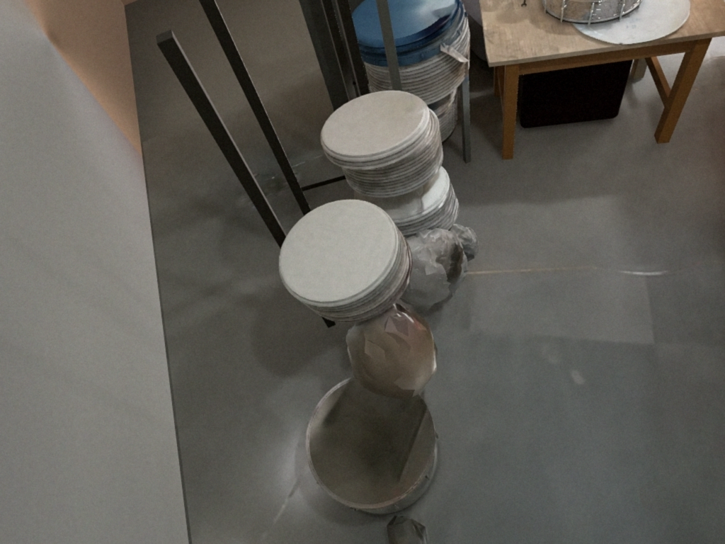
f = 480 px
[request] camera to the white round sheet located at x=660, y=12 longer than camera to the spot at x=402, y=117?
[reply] yes
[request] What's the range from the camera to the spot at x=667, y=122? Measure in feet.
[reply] roughly 5.8ft
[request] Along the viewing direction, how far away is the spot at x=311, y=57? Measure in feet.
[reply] roughly 8.7ft
